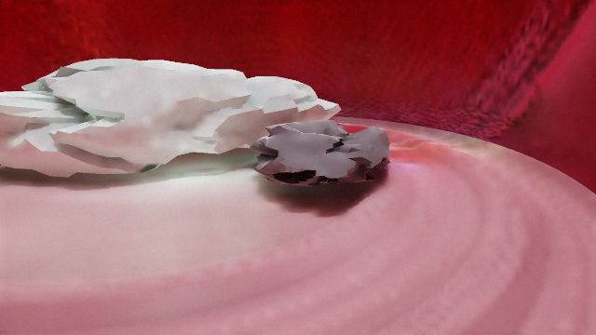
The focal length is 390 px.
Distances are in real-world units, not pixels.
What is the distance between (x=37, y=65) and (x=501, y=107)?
0.703ft

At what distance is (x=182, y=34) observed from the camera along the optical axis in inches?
8.83

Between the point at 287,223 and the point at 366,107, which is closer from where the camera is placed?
the point at 287,223

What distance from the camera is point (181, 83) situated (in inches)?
4.86

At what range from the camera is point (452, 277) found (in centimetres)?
6.5

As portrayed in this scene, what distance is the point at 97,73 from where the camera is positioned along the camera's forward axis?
12.6cm

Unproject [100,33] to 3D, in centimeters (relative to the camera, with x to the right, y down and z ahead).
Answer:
(-10.7, -7.3, 20.9)

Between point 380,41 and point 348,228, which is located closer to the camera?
point 348,228

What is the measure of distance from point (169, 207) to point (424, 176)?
7.5 cm

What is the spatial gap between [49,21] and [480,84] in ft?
0.678

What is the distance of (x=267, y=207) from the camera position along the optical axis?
0.323ft

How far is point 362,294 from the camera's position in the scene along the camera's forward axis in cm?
6.2

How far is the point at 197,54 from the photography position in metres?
0.228

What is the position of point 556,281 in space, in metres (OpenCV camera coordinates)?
(0.044, 0.019, 0.066)

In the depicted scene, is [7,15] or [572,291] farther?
[7,15]

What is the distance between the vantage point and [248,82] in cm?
14.0

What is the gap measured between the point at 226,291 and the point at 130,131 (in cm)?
7.2
